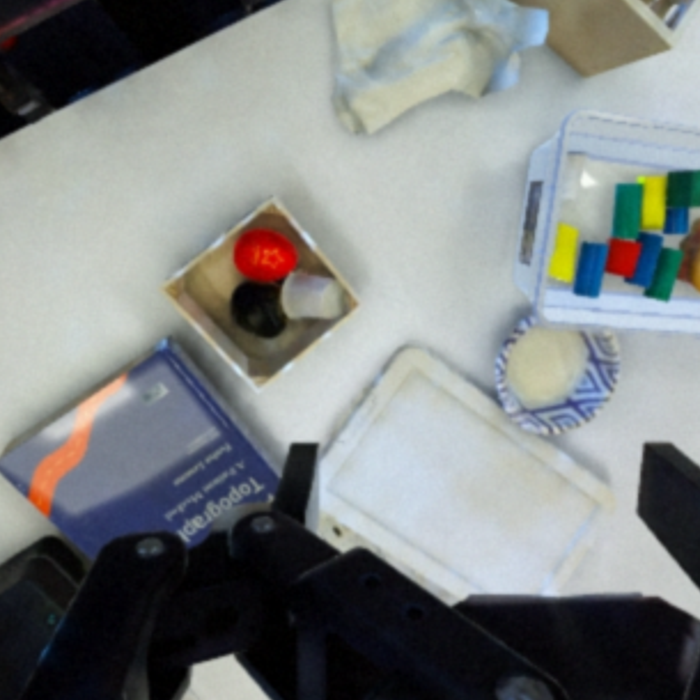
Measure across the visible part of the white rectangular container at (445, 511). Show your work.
Physical span ~ 19.5 cm
Edges: (407, 564), (512, 420)
Span in pixels = sqrt((512 - 407)**2 + (564 - 420)**2) = 178 px
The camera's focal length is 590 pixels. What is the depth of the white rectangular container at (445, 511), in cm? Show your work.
Depth = focal length * physical span / span in pixels = 590 * 19.5 / 178 = 64.6 cm
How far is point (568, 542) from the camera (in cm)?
69.7
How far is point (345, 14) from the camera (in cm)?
55.7
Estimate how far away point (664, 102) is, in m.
0.661
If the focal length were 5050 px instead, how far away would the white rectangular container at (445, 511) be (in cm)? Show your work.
Depth = focal length * physical span / span in pixels = 5050 * 19.5 / 178 = 553.2 cm
